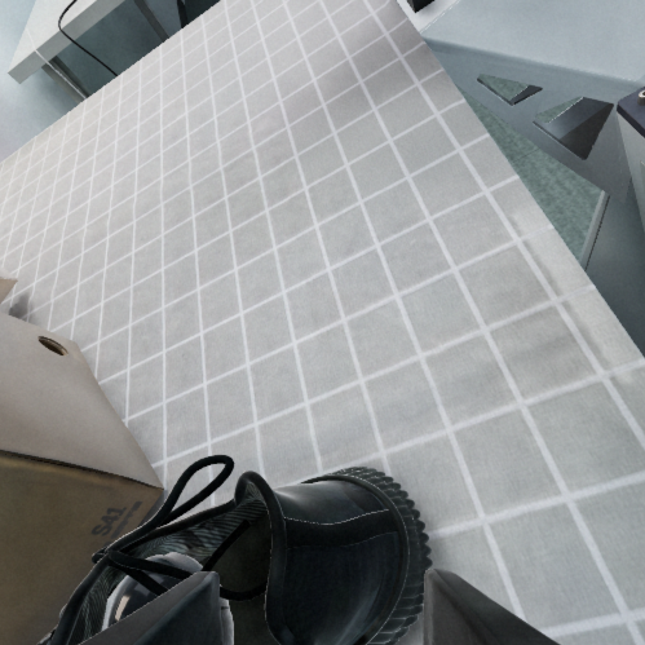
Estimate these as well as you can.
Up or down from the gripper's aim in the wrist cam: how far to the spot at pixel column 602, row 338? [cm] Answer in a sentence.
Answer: The spot at pixel column 602, row 338 is 7.0 centimetres up.
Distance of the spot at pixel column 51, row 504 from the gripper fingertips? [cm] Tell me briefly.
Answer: About 20.0 centimetres straight-line.
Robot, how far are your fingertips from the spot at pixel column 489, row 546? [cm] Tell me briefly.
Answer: 12.5 centimetres from the fingertips.
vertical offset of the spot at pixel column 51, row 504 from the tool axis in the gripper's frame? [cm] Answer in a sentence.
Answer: It's 1.9 centimetres down.
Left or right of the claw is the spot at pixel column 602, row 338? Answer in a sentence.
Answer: I'd say right.
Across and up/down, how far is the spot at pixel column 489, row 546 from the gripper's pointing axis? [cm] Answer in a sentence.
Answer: It's 7.4 centimetres right and 2.7 centimetres down.
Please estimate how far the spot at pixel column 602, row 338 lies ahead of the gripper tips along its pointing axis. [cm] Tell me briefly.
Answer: About 11.4 centimetres along the axis.
